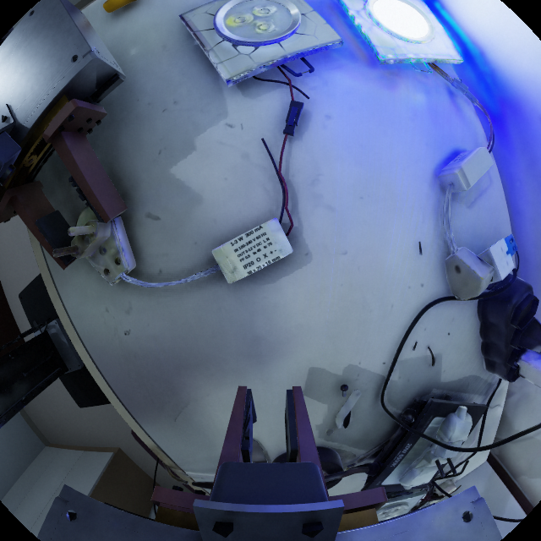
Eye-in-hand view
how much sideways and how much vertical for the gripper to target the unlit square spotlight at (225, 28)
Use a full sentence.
The gripper is lined up with the unlit square spotlight at (225, 28) once it moves 2.8 cm to the left and 21.6 cm up.
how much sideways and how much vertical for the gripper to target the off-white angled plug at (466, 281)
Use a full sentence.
The gripper is lined up with the off-white angled plug at (466, 281) once it moves 12.7 cm to the right and 5.7 cm up.
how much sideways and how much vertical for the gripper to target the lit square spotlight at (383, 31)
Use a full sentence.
The gripper is lined up with the lit square spotlight at (383, 31) once it moves 7.9 cm to the right and 22.9 cm up.
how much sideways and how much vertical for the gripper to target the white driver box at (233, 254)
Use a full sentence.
The gripper is lined up with the white driver box at (233, 254) once it moves 1.9 cm to the left and 7.1 cm up.
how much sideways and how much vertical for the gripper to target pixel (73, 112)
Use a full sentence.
The gripper is lined up with pixel (73, 112) once it moves 9.9 cm to the left and 15.4 cm up.
